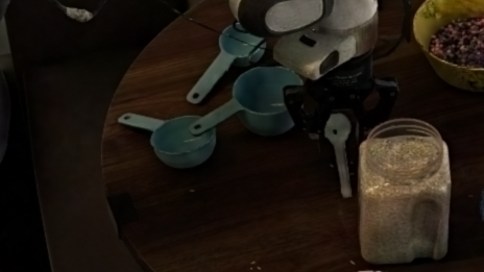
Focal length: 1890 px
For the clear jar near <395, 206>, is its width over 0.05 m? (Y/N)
Y

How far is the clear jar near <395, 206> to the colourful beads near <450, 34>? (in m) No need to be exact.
0.4 m

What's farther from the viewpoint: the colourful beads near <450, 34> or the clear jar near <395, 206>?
the colourful beads

